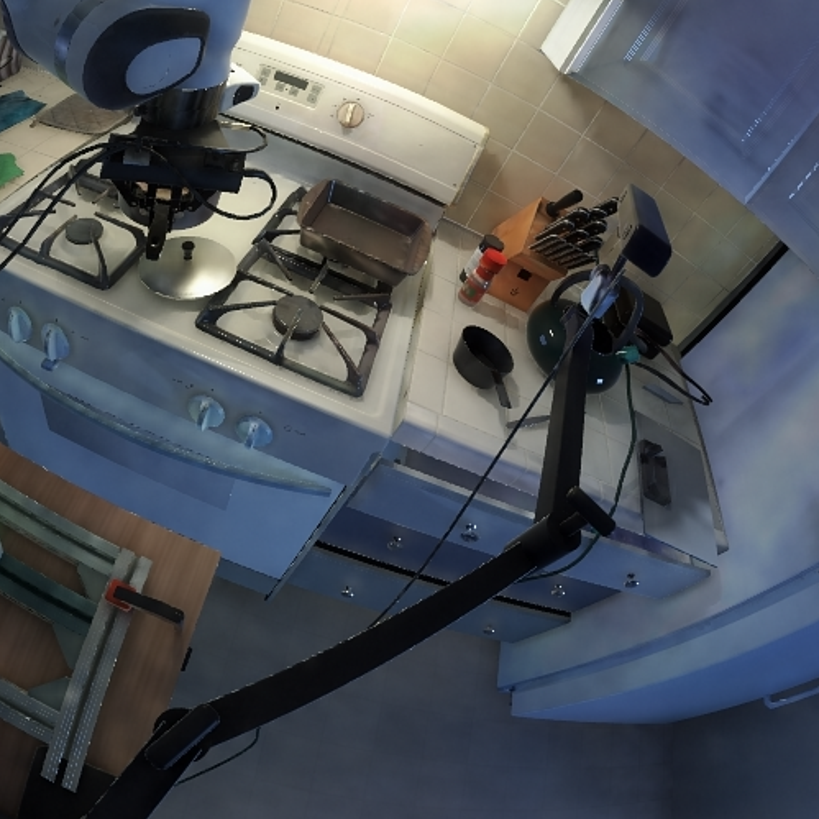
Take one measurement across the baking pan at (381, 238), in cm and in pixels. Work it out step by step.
Actual span ~ 23.9 cm
Opposite edges: (300, 204), (426, 259)
Apparent span = sqrt((426 - 300)**2 + (259 - 204)**2) = 137 px
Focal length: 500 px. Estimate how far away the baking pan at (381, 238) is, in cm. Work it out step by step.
Distance from the camera = focal length * actual span / apparent span = 500 * 23.9 / 137 = 87.2 cm
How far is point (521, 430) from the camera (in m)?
0.78
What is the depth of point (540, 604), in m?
1.17
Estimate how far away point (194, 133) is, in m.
0.40
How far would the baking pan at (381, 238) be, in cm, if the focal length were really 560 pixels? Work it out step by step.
Distance from the camera = focal length * actual span / apparent span = 560 * 23.9 / 137 = 97.7 cm
